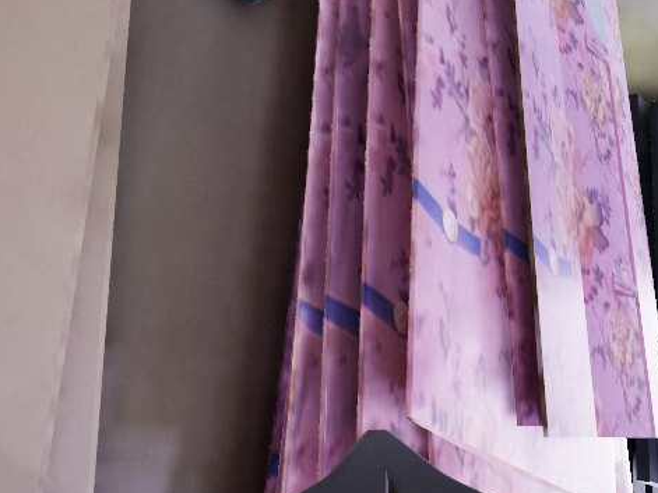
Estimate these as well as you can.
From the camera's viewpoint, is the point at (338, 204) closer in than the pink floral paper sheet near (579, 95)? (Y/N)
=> Y.
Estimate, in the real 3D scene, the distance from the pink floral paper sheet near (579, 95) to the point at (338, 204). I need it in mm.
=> 205 mm.
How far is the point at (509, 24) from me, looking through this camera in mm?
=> 325 mm.
